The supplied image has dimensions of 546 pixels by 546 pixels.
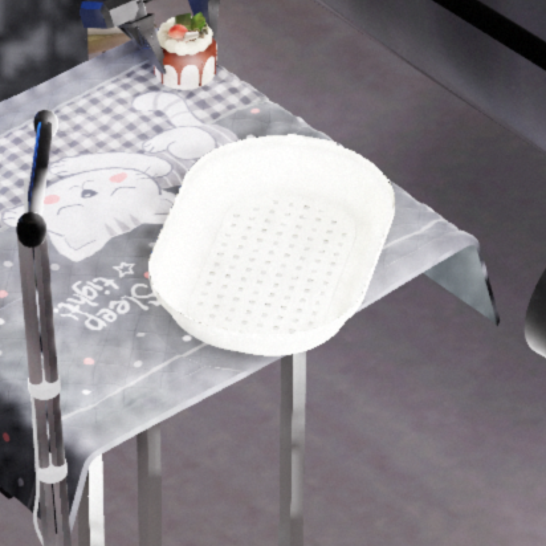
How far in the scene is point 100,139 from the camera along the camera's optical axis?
466.6cm

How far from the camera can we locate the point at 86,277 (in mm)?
4490

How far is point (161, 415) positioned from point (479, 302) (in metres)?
0.47

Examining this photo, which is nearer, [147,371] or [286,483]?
[147,371]

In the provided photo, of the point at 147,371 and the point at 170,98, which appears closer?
the point at 147,371

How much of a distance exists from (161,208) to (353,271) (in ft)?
0.73

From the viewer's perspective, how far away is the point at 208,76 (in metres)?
4.68

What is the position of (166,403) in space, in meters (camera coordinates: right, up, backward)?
(-0.104, -0.128, -4.339)

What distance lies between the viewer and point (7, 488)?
4380mm

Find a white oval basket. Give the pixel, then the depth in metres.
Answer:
(273, 277), 4.483 metres

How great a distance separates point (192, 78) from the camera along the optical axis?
4669mm

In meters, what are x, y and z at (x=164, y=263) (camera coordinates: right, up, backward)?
(-0.108, 0.010, -4.453)

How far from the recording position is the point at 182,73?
4663mm

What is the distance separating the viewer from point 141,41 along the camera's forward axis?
183.64 inches

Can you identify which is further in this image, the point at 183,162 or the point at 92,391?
the point at 183,162

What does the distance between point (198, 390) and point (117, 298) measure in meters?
0.17

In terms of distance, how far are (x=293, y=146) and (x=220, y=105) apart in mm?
156

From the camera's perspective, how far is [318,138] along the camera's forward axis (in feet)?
15.31
